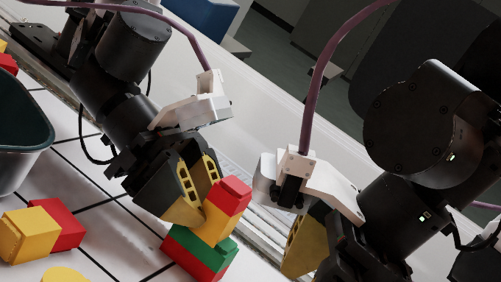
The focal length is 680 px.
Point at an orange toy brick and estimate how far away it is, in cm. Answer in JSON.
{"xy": [222, 224], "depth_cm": 64.2}
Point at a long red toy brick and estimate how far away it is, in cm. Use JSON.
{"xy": [183, 258], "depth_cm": 66.5}
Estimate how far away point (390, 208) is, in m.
0.470
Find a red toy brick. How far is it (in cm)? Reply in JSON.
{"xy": [231, 204], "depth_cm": 63.5}
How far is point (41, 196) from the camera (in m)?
0.653
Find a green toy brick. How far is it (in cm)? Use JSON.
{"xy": [188, 241], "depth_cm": 66.0}
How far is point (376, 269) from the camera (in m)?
0.455
